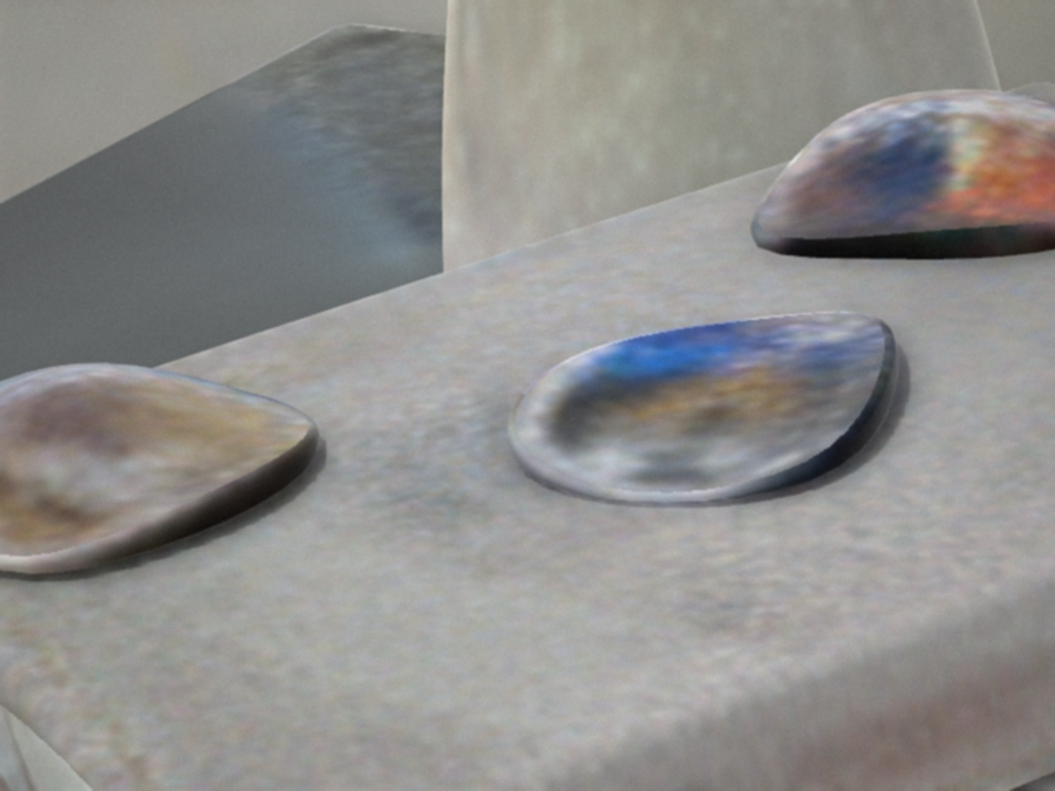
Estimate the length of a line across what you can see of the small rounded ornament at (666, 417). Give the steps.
Actual span ≈ 5.7 cm
Edges: (508, 438), (895, 389)
Span in pixels = √((895 - 508)² + (438 - 389)²) = 390 px
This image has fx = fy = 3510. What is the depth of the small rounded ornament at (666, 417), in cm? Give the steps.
Depth = focal length × actual span / span in pixels = 3510 × 5.7 / 390 = 51.3 cm
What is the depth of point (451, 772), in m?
0.44
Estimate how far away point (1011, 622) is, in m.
0.47
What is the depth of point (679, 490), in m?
0.50
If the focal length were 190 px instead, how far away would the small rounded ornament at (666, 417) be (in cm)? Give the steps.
Depth = focal length × actual span / span in pixels = 190 × 5.7 / 390 = 2.8 cm
